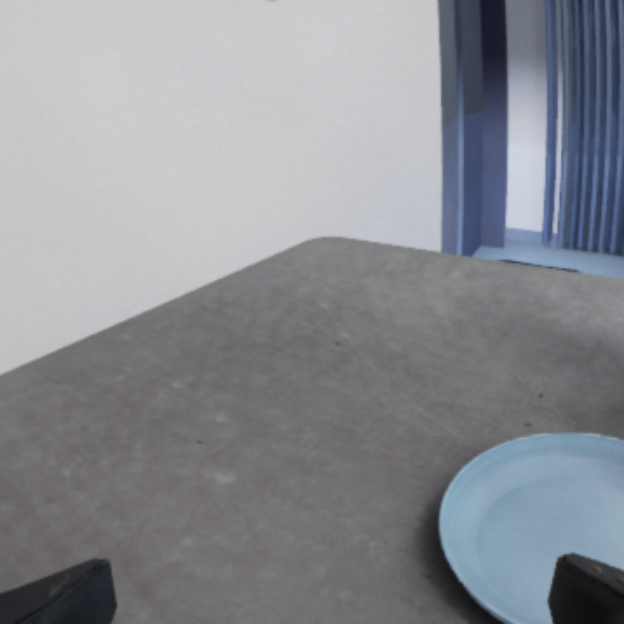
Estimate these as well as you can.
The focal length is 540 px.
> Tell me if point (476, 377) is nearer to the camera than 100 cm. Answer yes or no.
Yes.
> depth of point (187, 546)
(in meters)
0.356 m.
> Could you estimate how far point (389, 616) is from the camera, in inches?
11.7 in.
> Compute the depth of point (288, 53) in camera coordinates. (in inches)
34.3 in.
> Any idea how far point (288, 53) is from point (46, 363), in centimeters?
64.8 cm.
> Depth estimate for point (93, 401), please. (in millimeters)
530 mm.
